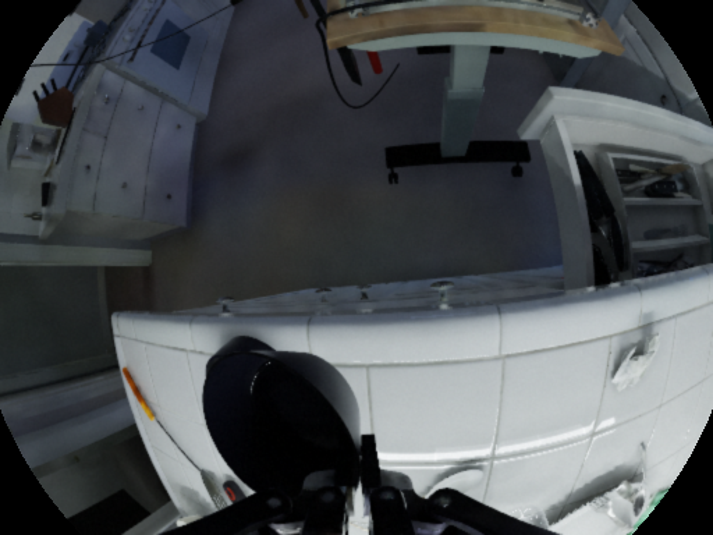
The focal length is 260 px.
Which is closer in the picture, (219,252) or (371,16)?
(371,16)

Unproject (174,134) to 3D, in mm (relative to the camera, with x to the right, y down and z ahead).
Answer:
(-1102, -806, 1195)

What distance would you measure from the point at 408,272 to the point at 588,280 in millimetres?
869

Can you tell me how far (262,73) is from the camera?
4.389 ft

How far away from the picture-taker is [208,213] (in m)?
1.41

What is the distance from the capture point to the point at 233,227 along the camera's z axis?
4.434 ft

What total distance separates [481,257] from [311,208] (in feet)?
2.64

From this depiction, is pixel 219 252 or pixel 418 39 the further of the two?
pixel 219 252

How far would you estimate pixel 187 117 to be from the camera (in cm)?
127.4

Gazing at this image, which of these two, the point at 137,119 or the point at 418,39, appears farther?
the point at 137,119

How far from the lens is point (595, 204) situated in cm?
26.4

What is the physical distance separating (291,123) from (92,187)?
1.08m

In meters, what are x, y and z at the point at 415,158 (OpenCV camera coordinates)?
(0.243, -0.449, 1.005)

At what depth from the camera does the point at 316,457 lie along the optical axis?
13.2 centimetres

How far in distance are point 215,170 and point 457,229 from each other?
141.9cm

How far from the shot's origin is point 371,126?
1.15m

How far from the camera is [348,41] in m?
0.34

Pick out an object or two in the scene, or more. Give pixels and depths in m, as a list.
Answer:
- cutlery tray [639,220]: 0.261 m
- utensil [596,190]: 0.261 m
